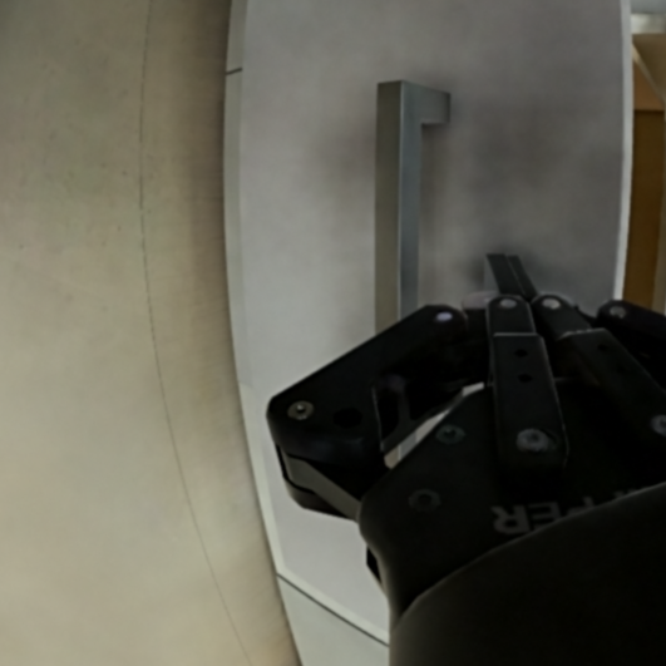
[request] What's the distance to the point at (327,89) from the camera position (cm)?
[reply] About 20.5 centimetres from the camera.
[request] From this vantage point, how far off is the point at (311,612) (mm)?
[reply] That's 851 millimetres.
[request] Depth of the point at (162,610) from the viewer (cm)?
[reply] It's 81.5 centimetres away.
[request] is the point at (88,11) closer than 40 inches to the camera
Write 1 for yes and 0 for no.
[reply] 1
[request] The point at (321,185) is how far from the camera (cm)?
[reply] Around 22.3 centimetres.
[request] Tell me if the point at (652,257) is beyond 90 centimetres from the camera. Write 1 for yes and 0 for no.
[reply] 0
